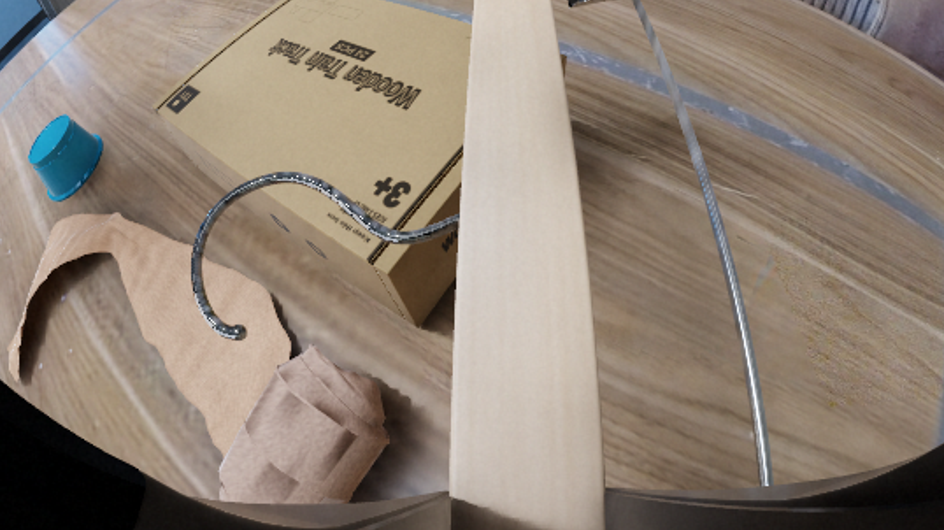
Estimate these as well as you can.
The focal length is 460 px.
[request] does the gripper need to shift left to line up with the crumpled brown strip seen at 258,432
(yes/no)
[reply] yes
[request] Would the gripper have to move left or right to meet the blue cup seen at 53,162?
[reply] left
[request] Determine if the end effector, advanced 4.3 centimetres along its pointing direction, would still be short of the crumpled brown strip seen at 258,432. (yes/no)
[reply] yes
[request] How far must I push the gripper forward so the fingertips line up with the blue cup seen at 53,162 in centimetres?
[reply] 19.1 centimetres
[request] up or down, gripper frame, gripper line to the blue cup seen at 53,162, how far
[centimetres]
[reply] up by 6.6 centimetres
